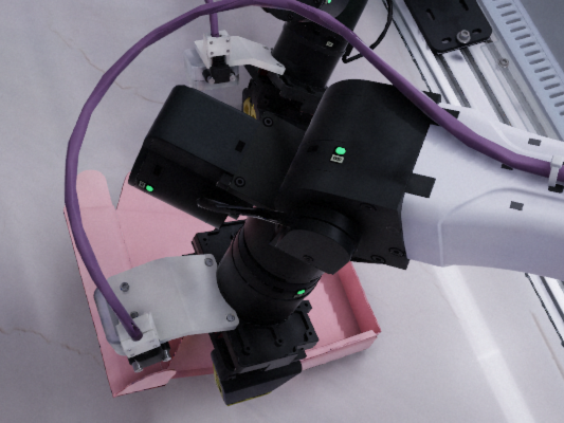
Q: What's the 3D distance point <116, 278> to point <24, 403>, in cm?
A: 23.2
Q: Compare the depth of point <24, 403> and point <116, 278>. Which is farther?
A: point <24, 403>
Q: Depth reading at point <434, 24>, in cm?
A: 84.5
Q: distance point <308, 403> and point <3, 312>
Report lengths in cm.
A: 27.5
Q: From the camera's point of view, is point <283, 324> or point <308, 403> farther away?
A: point <308, 403>
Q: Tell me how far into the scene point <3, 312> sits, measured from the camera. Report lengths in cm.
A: 69.1
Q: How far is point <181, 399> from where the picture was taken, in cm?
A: 67.1
